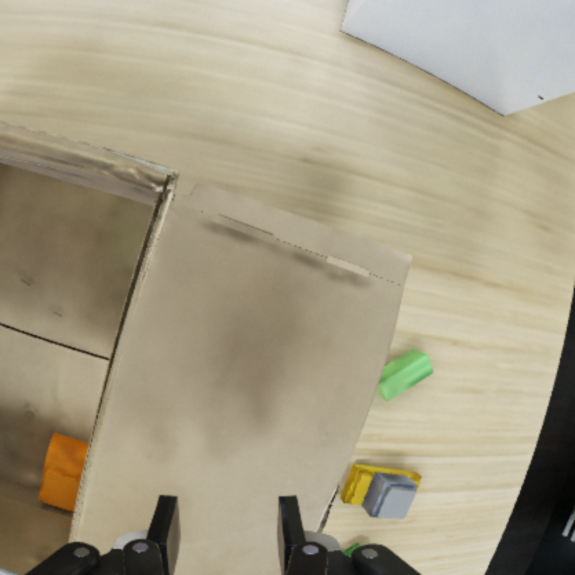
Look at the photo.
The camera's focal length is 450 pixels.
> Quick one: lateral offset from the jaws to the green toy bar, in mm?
135 mm to the right.
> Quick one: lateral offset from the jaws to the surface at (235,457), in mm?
3 mm to the right.
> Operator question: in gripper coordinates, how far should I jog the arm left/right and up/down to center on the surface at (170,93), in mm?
41 mm to the left, 223 mm up.
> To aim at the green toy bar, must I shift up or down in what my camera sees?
Up.
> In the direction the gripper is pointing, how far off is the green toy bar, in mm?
Around 135 mm.
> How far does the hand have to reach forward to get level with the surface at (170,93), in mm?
Around 121 mm.
